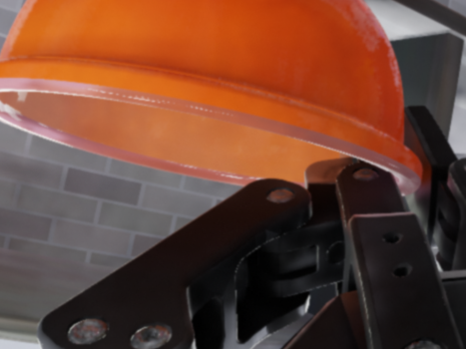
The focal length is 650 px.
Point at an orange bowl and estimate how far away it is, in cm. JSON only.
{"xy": [162, 56], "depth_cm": 10.8}
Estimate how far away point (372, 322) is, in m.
0.077
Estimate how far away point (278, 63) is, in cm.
11.1
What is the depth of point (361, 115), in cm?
11.9
